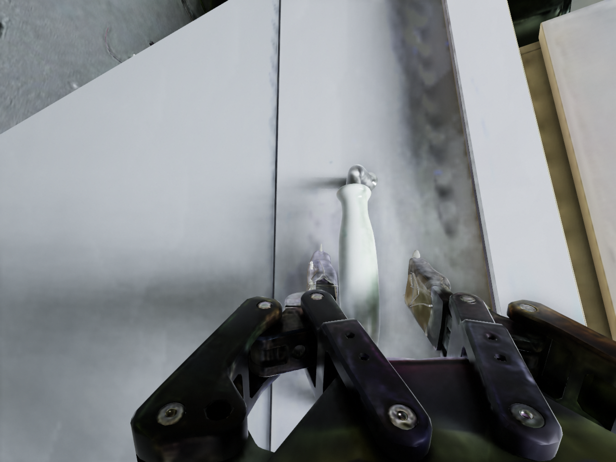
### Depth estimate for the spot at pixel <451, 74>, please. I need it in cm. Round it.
20 centimetres.

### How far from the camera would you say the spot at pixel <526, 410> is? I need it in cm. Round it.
7 centimetres.

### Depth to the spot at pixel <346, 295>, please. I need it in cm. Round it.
16 centimetres.

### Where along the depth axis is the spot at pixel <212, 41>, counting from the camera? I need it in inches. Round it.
13 inches.

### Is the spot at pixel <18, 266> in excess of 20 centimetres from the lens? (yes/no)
Yes.

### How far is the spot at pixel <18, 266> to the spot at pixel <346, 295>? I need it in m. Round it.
0.45 metres.

